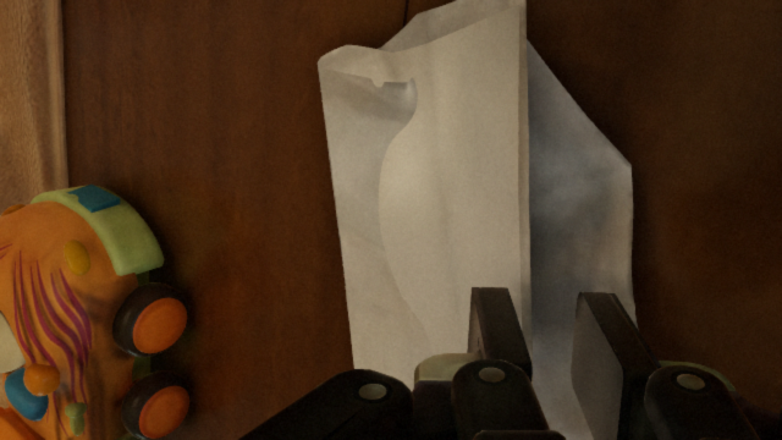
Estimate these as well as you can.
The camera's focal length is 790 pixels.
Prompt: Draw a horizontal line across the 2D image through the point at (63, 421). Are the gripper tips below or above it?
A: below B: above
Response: B

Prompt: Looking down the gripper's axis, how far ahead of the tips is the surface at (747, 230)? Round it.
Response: 1 cm

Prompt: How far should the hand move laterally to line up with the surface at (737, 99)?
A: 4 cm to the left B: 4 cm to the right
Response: B

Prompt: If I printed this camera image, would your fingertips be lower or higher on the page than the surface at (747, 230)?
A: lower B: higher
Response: A

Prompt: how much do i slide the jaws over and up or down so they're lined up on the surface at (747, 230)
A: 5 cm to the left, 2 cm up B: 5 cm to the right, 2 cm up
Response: B

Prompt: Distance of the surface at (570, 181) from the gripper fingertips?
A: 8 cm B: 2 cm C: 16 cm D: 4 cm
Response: D

